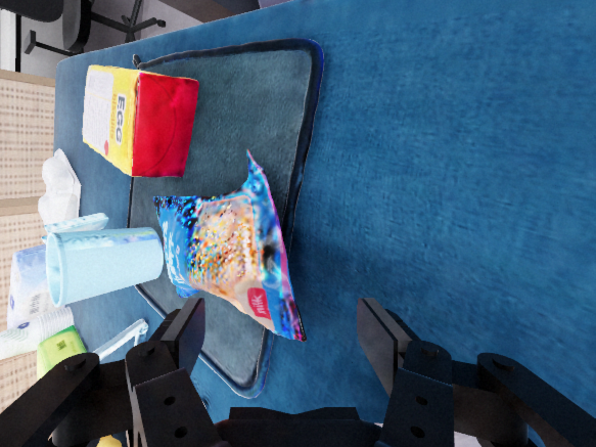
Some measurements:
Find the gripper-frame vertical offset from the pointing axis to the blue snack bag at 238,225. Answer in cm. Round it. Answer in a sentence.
The TCP, moving up or down in the gripper's own frame to center on the blue snack bag at 238,225, needs to go 3 cm up.
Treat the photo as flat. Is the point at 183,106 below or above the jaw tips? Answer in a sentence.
In the photo, the point at 183,106 is above the jaw tips.
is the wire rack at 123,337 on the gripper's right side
No.
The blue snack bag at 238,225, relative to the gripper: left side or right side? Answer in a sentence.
The side of the gripper that the blue snack bag at 238,225 is on is the left.
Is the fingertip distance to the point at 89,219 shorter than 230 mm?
No.
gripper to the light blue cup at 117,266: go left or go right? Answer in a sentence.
With respect to the fingers, the light blue cup at 117,266 is located on the left.
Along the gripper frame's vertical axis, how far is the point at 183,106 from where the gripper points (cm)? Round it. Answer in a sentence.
The gripper's vertical error to the point at 183,106, expressed in its own frame, is 14 cm up.
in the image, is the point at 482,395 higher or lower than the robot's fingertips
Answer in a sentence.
The point at 482,395 is lower in the image.
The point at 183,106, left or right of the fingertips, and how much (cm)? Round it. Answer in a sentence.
To be in line with the point at 183,106, the fingertips should slide 9 cm to the left.
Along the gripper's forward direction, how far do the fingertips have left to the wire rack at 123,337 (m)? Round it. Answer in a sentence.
The gripper's remaining advance to be level with the wire rack at 123,337 is 0.22 m.
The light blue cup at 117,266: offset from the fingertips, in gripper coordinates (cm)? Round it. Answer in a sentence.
Using the gripper's own axes, the move from the fingertips to the light blue cup at 117,266 is 17 cm to the left, 3 cm down and 16 cm forward.
